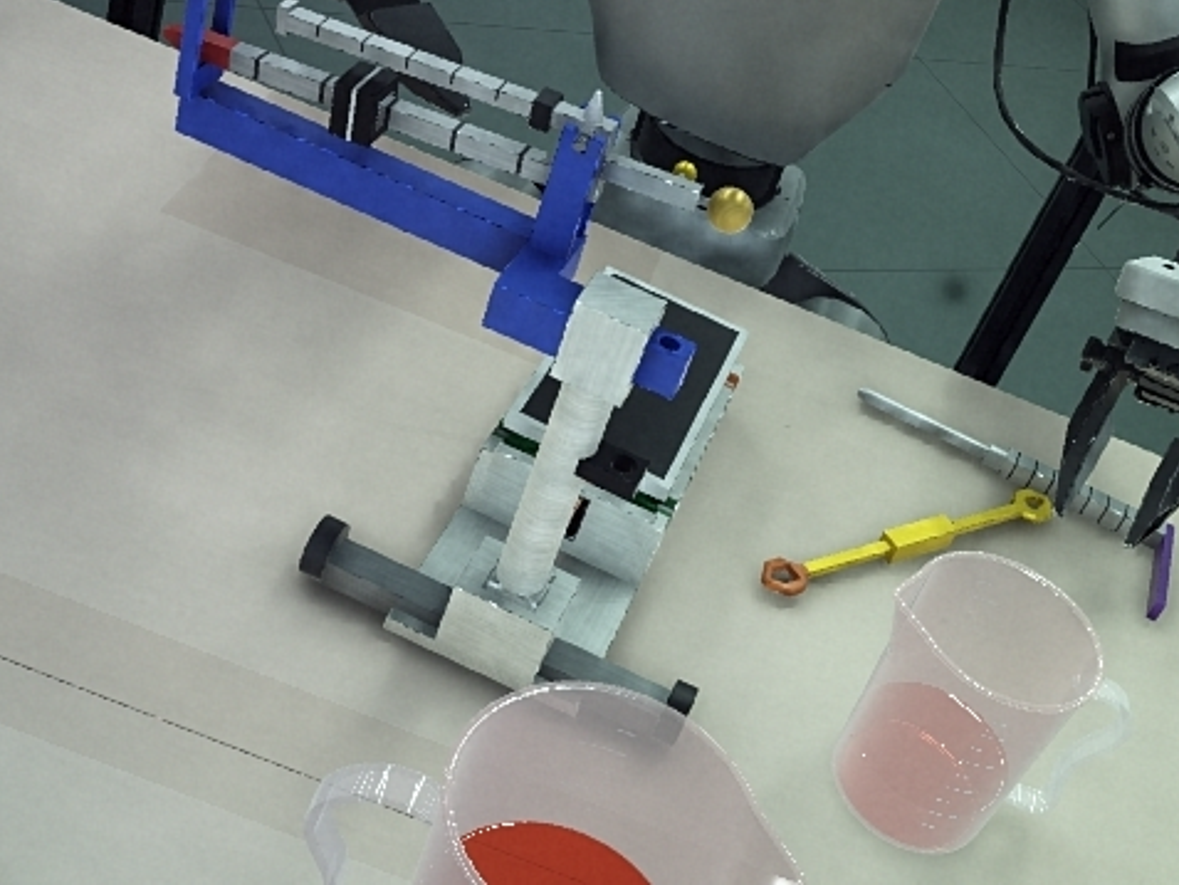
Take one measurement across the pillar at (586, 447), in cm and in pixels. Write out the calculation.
Real size ≈ 3.8 cm
Endpoints: (543, 434), (647, 466)
Size in pixels = √((647 - 543)² + (466 - 434)²) = 109 px
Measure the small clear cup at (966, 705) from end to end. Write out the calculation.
Real size ≈ 11.8 cm
Endpoints: (850, 813), (1077, 603)
Size in pixels = √((1077 - 850)² + (813 - 603)²) = 309 px
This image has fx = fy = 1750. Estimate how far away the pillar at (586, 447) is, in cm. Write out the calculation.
Depth = focal length × real size / size in pixels = 1750 × 3.8 / 109 = 61.0 cm
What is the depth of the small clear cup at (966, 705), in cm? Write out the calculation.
Depth = focal length × real size / size in pixels = 1750 × 11.8 / 309 = 66.8 cm
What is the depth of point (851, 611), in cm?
76.1
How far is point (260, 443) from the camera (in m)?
0.712
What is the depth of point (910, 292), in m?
2.510
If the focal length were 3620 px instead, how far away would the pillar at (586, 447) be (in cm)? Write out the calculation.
Depth = focal length × real size / size in pixels = 3620 × 3.8 / 109 = 126.2 cm
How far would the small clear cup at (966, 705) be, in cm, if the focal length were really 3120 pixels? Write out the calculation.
Depth = focal length × real size / size in pixels = 3120 × 11.8 / 309 = 119.1 cm
